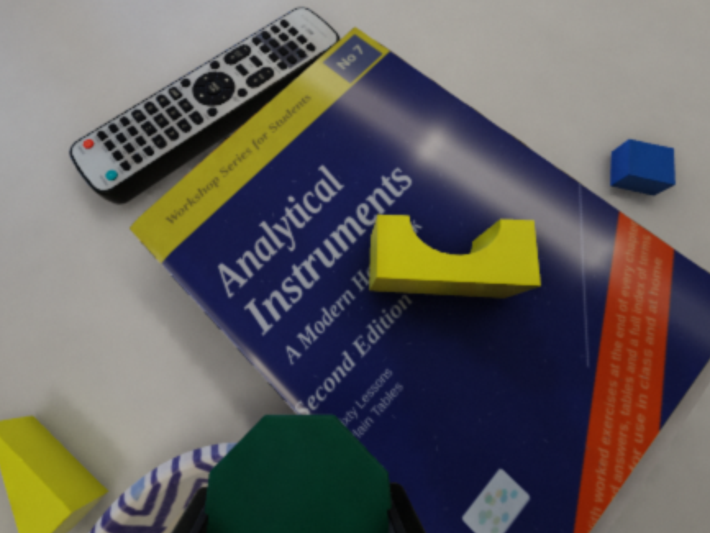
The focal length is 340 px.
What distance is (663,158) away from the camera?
251 mm

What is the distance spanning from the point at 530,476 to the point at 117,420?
0.208 meters

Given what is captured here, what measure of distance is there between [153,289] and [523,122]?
287mm

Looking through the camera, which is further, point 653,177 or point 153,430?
point 653,177

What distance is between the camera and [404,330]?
0.162m

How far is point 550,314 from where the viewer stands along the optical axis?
6.67 inches

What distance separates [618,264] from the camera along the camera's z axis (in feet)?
0.583

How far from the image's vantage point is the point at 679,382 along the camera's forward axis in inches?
6.54

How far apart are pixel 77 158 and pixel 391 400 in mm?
240

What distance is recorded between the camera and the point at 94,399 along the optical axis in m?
0.177

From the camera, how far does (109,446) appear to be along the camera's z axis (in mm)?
172

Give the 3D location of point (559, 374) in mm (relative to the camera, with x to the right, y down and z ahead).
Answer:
(86, 47, 163)

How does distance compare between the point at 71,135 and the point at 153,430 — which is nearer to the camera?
the point at 153,430

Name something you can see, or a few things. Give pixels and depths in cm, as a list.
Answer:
- yellow block (392, 248): 13.9 cm
- green octagonal block (302, 502): 7.0 cm
- yellow wedge (51, 489): 14.0 cm
- remote control (209, 110): 21.7 cm
- blue block (638, 156): 25.0 cm

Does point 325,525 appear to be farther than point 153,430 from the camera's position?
No

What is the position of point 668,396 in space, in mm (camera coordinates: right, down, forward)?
(129, 55, 164)

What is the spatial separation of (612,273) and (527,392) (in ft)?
0.231

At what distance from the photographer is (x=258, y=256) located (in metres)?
0.166
